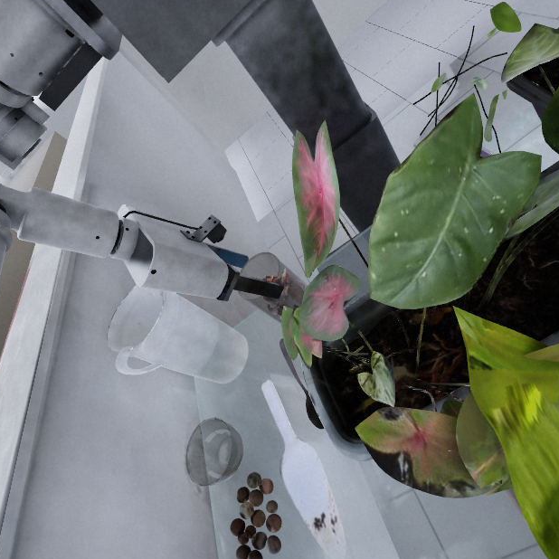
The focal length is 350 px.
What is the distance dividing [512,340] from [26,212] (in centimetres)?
37.1

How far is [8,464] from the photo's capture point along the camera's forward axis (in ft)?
1.29

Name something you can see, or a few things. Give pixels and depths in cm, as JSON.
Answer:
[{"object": "translucent plastic jug", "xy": [202, 348], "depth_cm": 59.0}, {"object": "white plastic trowel", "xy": [294, 463], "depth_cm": 52.8}, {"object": "small clear glass bowl", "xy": [219, 442], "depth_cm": 62.8}, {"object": "long grey planter", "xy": [469, 323], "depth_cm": 14.8}]

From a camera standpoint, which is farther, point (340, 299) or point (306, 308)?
point (306, 308)

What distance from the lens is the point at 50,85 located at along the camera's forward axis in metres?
0.48

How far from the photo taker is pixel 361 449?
363 millimetres

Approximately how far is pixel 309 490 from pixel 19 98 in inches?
26.87

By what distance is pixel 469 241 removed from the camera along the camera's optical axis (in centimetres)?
22.7

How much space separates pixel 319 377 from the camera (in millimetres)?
444

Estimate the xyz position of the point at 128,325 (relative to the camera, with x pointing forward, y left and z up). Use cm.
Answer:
(62.0, 26.5, -8.0)

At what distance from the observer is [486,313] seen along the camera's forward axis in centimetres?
39.3

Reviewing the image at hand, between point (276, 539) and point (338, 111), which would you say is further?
point (338, 111)

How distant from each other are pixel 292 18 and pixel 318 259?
1.176 feet

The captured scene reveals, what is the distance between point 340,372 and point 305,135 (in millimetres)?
390

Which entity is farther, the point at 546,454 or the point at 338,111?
the point at 338,111

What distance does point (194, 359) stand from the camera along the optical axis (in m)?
0.59

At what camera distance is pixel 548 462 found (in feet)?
0.47

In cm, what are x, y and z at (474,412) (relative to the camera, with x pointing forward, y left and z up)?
(17.6, -9.7, -6.6)
